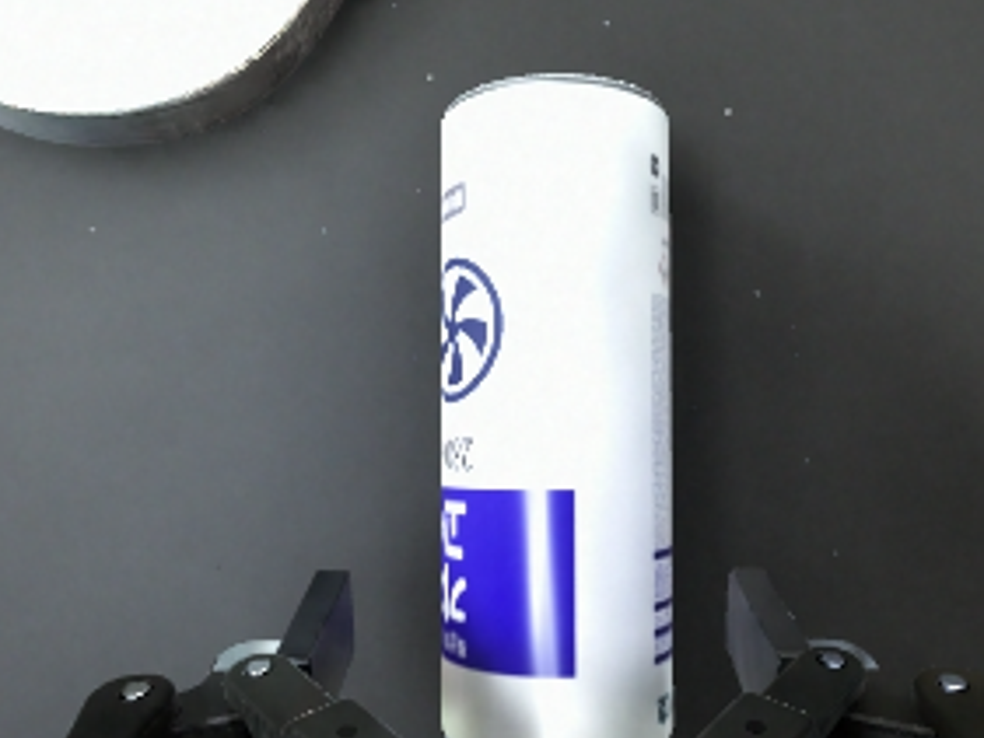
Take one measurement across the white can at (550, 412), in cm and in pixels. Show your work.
True size ≈ 5.7 cm
Edges: (442, 412), (672, 412)
Apparent size = 672 − 442 = 230 px
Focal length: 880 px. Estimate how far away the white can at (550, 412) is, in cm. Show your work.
Distance from the camera = focal length × true size ÷ apparent size = 880 × 5.7 ÷ 230 = 21.8 cm
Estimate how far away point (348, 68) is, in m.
0.268
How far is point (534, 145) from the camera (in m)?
0.207
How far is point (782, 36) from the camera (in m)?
0.269
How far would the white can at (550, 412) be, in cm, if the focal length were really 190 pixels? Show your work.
Distance from the camera = focal length × true size ÷ apparent size = 190 × 5.7 ÷ 230 = 4.7 cm
